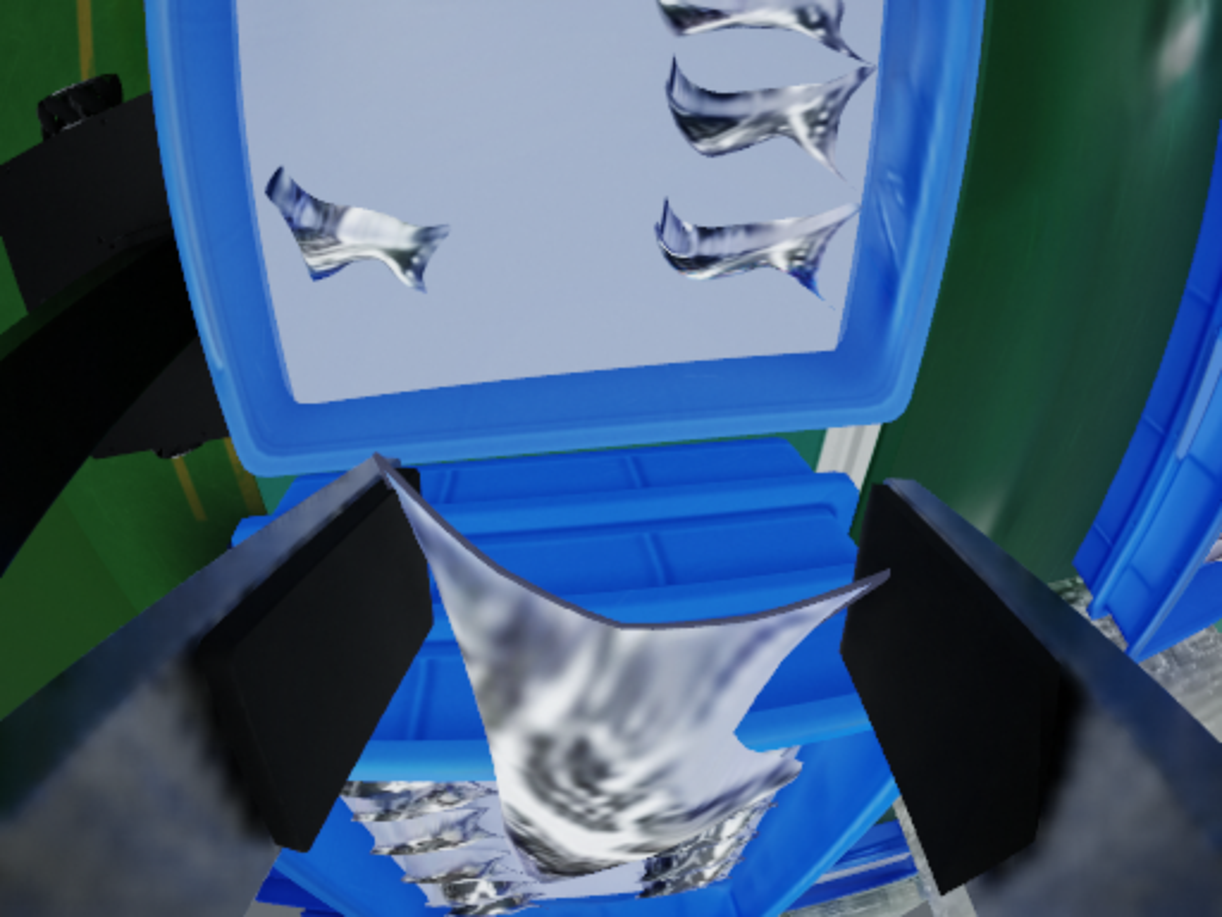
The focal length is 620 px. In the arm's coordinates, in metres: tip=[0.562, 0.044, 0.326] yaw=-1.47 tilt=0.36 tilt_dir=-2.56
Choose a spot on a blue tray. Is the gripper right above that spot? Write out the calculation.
Blue tray: at (182, 32)
Spot straight below the gripper: (557, 179)
Gap right in the image ≈ -0.168 m
Gap up in the image ≈ 0.100 m
Image right, in the arm's axes = (cos(yaw), sin(yaw)) = (cos(-1.47), sin(-1.47)) = (0.101, -0.995)
Image up, in the arm's axes = (-sin(yaw), cos(yaw)) = (0.995, 0.101)
Move = gap right · image right + gap up · image up = -0.168 · (0.101, -0.995) + 0.100 · (0.995, 0.101) = (0.083, 0.177) m
Goal = tip + move = (0.562, 0.044) + (0.083, 0.177) = (0.645, 0.221) m
Length of the move = √(0.083² + 0.177²) = 0.195 m
Lined up (within 0.02 m)? 0.195 ≥ 0.02, so no
